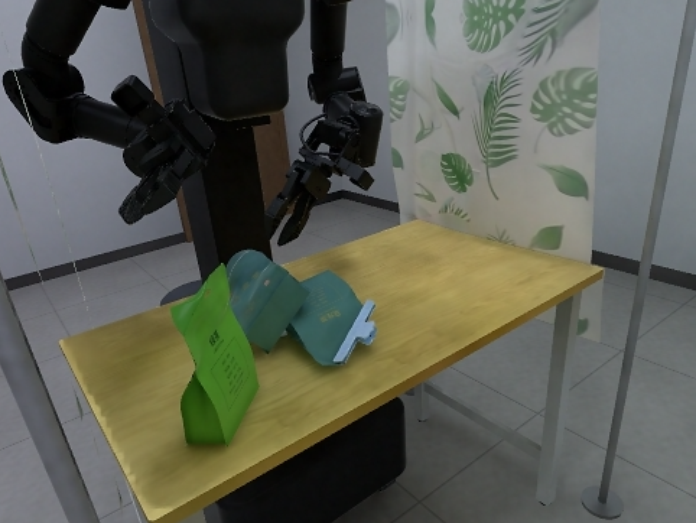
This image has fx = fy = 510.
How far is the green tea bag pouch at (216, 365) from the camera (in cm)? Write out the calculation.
Real span ~ 23.5 cm
Endpoints: (207, 277), (224, 443)
Apparent span = sqrt((224 - 207)**2 + (443 - 277)**2) = 167 px
Distance from the camera = focal length * real span / apparent span = 510 * 23.5 / 167 = 71.8 cm
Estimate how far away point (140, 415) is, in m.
0.81
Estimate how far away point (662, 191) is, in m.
1.07
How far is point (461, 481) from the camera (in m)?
1.58
